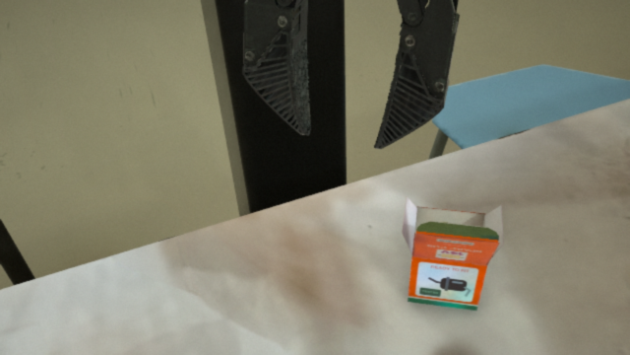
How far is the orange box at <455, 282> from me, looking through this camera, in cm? 38.9 centimetres
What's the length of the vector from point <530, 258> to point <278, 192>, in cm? 44.2 centimetres
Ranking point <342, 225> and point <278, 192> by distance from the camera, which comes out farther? point <278, 192>
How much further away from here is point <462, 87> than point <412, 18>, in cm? 96.7 centimetres
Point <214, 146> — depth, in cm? 198.9 centimetres
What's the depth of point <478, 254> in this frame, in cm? 35.5 centimetres
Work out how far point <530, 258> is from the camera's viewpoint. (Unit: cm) 43.7 centimetres
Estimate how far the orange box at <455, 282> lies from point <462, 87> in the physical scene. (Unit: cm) 90.0 centimetres
